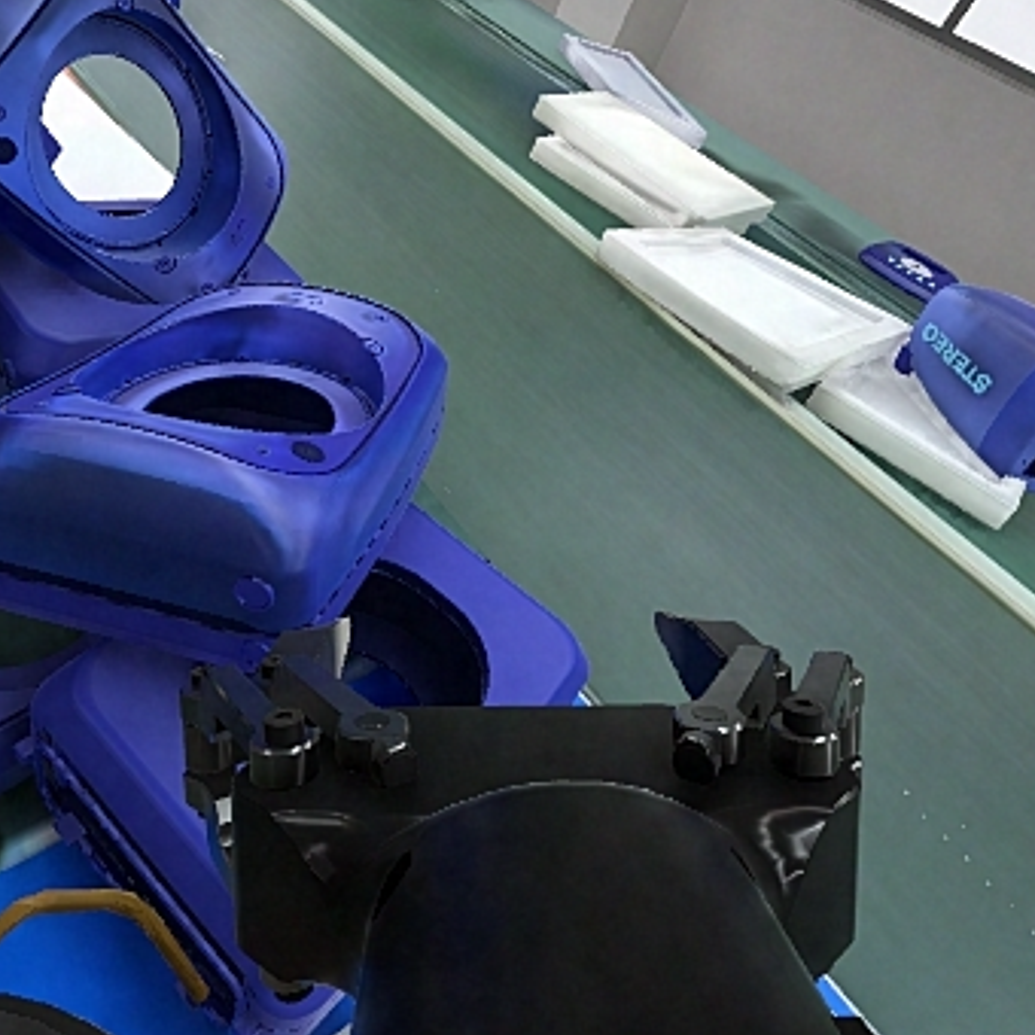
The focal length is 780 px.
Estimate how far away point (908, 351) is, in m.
1.072
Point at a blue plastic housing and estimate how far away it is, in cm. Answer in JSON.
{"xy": [254, 528], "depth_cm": 27.7}
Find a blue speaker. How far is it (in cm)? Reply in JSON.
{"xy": [1006, 372], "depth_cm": 91.6}
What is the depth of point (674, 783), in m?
0.113
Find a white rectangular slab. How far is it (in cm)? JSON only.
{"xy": [756, 308], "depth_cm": 101.4}
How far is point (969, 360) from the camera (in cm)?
96.3
